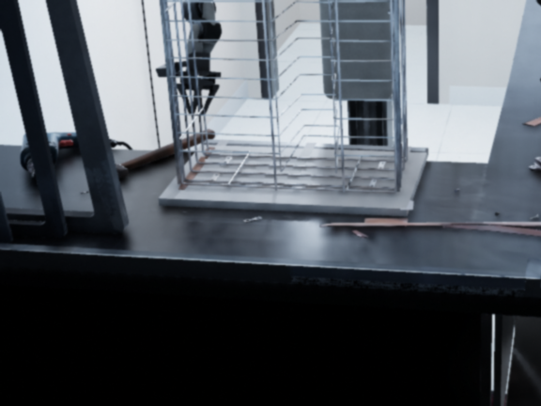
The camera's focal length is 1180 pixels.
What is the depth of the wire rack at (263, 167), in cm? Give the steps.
True size: about 50.5 cm
Edge pixels: (170, 106), (406, 108)
Size in pixels = sqrt((406 - 170)^2 + (108 - 106)^2) = 236 px
Distance from the camera = focal length * true size / size in pixels = 1180 * 50.5 / 236 = 252.5 cm
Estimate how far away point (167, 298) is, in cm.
226.2
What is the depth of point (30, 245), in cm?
228.0
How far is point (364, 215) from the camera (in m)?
2.444
